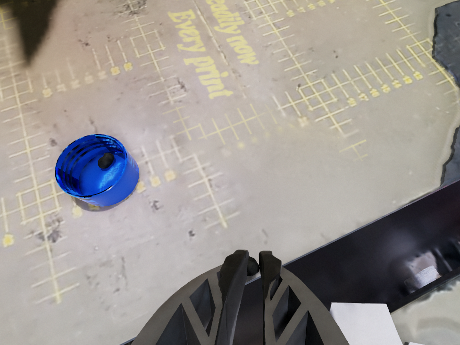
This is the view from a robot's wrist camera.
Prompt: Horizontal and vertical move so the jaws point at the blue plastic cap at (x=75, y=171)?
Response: Left by 11.3 cm, up by 2.1 cm

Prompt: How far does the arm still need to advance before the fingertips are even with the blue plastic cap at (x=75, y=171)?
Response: 6.8 cm

